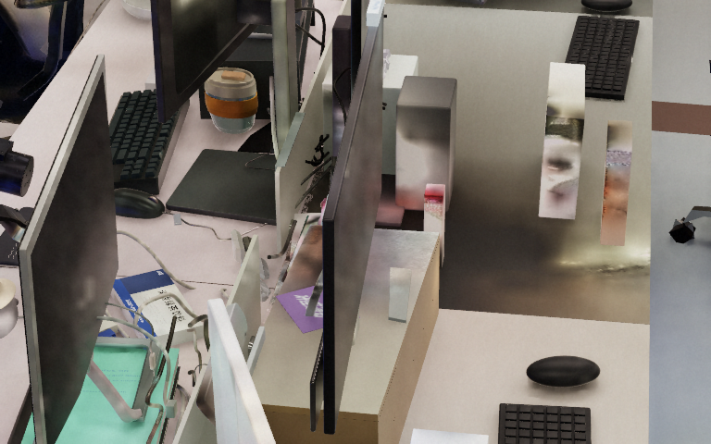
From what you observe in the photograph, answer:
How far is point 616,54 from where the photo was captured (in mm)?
3547

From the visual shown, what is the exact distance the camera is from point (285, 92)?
2.98 metres

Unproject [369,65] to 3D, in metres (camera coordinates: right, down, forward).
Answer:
(0.019, -0.205, 2.349)

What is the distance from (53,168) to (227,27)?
800 mm

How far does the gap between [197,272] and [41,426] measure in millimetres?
787

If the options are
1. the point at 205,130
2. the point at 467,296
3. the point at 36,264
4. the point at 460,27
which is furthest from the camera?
the point at 460,27

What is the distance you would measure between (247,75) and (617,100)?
706 mm

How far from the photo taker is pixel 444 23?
3728 mm

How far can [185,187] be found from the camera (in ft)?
10.17

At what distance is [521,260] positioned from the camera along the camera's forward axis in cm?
290.1

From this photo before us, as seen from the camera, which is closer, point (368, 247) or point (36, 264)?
point (36, 264)

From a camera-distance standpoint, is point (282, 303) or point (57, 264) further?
point (282, 303)

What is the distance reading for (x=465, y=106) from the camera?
133.39 inches

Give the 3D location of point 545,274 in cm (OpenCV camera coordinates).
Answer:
(30.3, 8.3, 286.3)

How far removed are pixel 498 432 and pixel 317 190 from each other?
0.77m

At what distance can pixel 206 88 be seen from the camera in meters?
3.26

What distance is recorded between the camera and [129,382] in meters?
2.44
